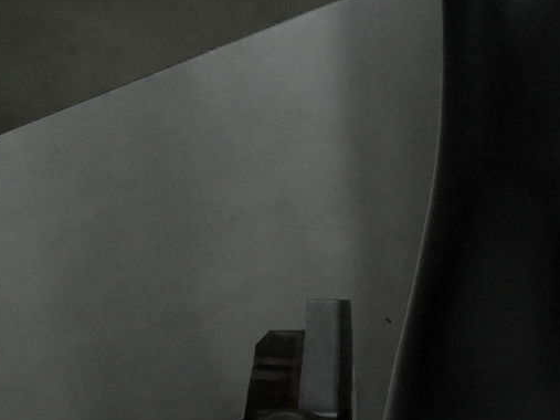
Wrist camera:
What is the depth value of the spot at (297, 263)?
0.234 metres.
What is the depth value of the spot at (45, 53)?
1.130 metres.
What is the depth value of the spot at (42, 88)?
1.134 metres.
